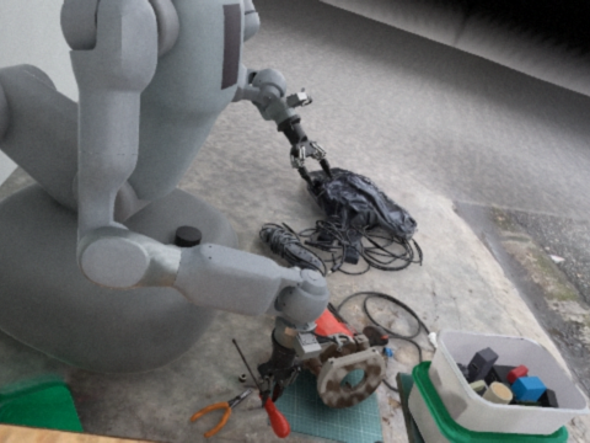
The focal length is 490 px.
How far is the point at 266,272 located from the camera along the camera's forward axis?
84.5 cm

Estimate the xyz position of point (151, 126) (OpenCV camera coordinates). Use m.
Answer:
(-0.271, -0.180, 0.915)

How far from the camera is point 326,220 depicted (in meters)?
1.877

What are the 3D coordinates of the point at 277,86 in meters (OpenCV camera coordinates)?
(-0.047, -0.355, 1.284)

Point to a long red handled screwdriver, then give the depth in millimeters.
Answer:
(274, 415), 1022 millimeters

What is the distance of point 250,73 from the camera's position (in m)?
1.314

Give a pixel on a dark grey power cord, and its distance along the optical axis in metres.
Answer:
(334, 313), 1.354 metres

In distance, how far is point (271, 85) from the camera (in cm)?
128.1

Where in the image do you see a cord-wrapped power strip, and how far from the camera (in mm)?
(300,259), 1581 mm

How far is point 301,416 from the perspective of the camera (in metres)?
1.133

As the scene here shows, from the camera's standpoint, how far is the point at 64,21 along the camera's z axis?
693mm

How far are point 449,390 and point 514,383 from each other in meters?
0.094

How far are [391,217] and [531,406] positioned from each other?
1.364m

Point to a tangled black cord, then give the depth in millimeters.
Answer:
(330,228), 1796 millimeters

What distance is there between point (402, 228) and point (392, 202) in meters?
0.140

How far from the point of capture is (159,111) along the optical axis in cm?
88.5

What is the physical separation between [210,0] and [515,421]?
778mm

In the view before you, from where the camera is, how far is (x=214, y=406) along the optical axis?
1082 mm

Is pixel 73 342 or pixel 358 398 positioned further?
pixel 358 398

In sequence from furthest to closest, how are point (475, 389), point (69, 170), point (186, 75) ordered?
point (69, 170)
point (186, 75)
point (475, 389)

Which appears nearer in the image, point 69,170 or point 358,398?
point 69,170
